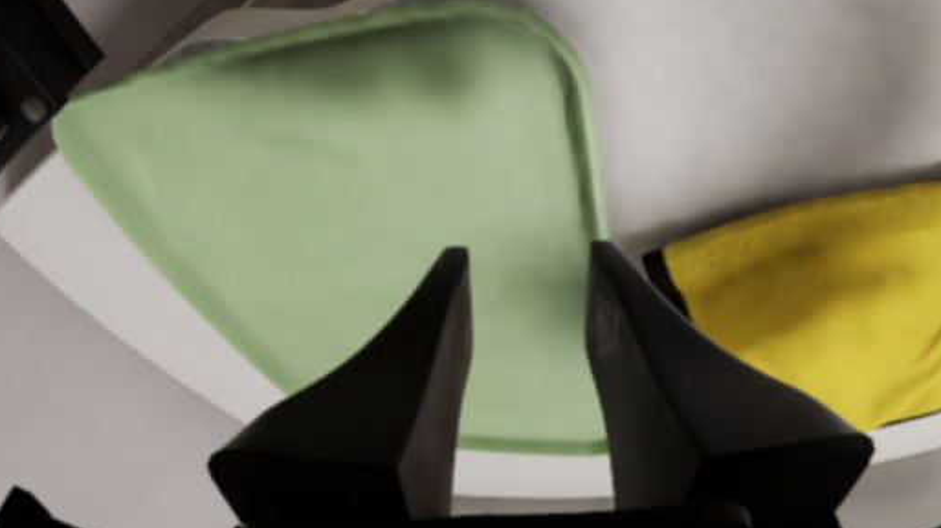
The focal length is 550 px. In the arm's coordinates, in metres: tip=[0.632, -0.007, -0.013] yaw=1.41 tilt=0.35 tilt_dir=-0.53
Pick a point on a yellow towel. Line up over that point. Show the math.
Yellow towel: at (886, 330)
Going straight down, the gripper lands at: (554, 82)
Offset right in the image ≈ 0.186 m
Offset up in the image ≈ -0.127 m
Image right, in the arm's axes = (cos(yaw), sin(yaw)) = (cos(1.41), sin(1.41)) = (0.160, 0.987)
Image up, in the arm's axes = (-sin(yaw), cos(yaw)) = (-0.987, 0.160)
Move = offset right × image right + offset up × image up = 0.186 × (0.160, 0.987) + (-0.127) × (-0.987, 0.160) = (0.155, 0.163) m
Target = tip + move = (0.632, -0.007) + (0.155, 0.163) = (0.787, 0.156) m
Length of the move = √(0.155² + 0.163²) = 0.225 m
Lined up before the move (within 0.02 m)? 0.225 ≥ 0.02, so no
